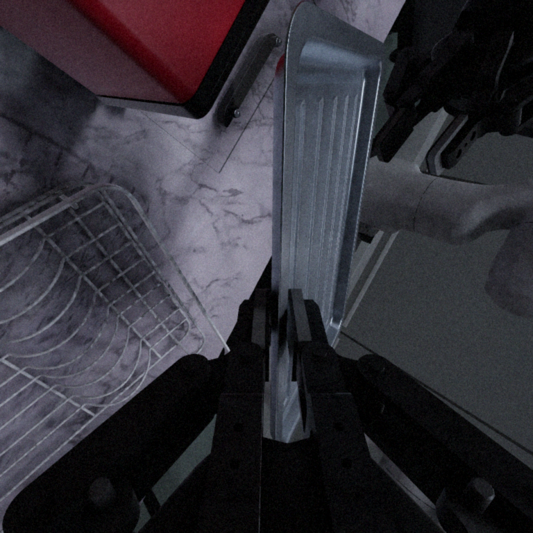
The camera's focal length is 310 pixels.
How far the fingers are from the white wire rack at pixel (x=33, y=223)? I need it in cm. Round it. Around 20 cm.
